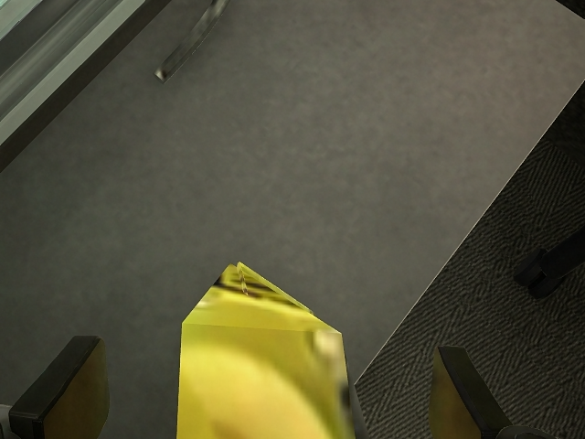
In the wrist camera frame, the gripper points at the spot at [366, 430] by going down.
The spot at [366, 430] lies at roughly 19 centimetres from the camera.
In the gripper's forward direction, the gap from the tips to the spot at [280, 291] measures 2 centimetres.
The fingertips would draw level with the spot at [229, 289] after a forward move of 1 centimetre.
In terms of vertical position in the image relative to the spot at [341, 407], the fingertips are further up.
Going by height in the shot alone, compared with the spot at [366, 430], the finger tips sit higher.
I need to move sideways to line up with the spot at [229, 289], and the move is 1 centimetre left.
